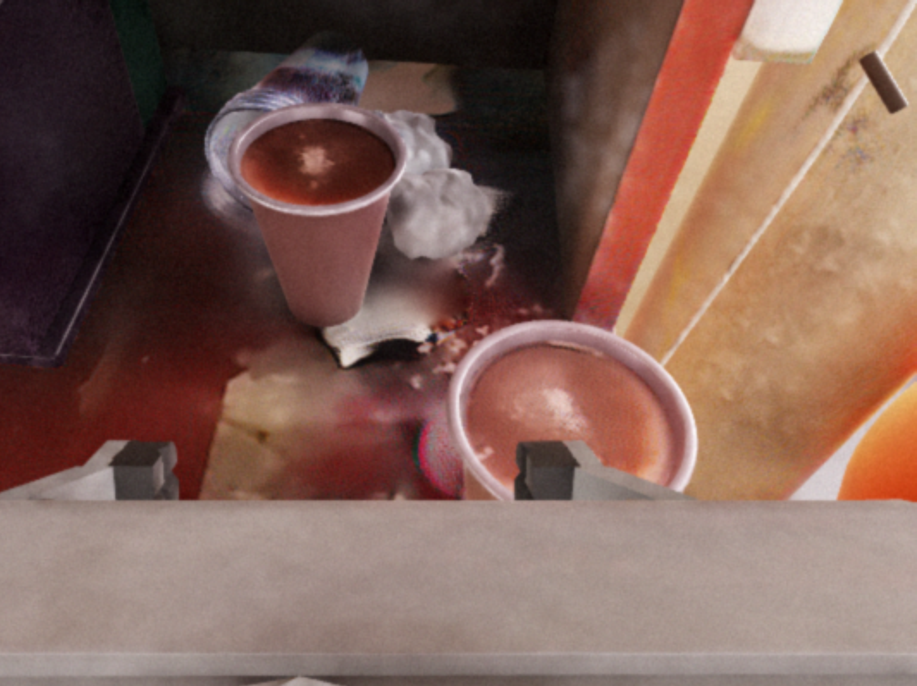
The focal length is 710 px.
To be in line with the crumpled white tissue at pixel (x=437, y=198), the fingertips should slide 5.2 cm to the right.
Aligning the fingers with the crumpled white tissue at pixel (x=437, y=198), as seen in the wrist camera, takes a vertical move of 4.6 cm up.
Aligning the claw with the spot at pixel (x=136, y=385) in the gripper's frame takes 13.0 cm to the left and 5.8 cm down.
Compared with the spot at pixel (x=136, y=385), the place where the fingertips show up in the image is lower.
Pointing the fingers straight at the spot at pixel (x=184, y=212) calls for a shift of 12.6 cm to the left and 3.4 cm up.
